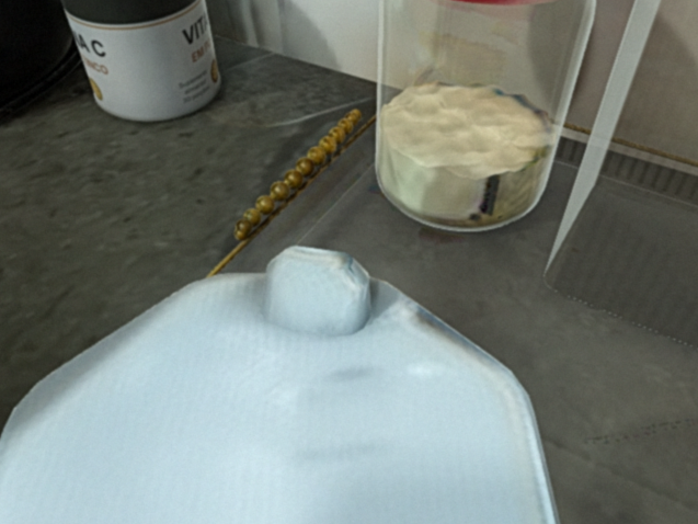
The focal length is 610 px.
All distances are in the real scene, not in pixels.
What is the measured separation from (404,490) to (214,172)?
0.333m

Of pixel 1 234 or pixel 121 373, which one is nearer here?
pixel 121 373

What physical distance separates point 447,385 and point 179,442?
0.042 metres

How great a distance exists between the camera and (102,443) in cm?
9.0

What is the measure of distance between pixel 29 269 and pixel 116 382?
0.275 m

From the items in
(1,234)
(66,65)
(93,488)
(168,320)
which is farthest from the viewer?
(66,65)

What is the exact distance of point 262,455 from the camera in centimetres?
8.9

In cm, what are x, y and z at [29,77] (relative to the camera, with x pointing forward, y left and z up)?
(44.9, 23.5, 13.5)

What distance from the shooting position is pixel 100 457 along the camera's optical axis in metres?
0.089

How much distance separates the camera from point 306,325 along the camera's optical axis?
10.4 cm

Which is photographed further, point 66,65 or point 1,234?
point 66,65

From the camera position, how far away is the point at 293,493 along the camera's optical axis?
0.279ft

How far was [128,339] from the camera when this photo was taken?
10.3 cm

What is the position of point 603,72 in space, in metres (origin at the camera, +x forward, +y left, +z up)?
(0.383, -0.159, 0.118)

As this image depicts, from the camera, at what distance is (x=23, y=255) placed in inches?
13.44

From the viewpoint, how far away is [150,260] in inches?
13.30

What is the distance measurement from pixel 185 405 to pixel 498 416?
48 mm

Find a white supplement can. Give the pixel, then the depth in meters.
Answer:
[134,58], 0.395 meters
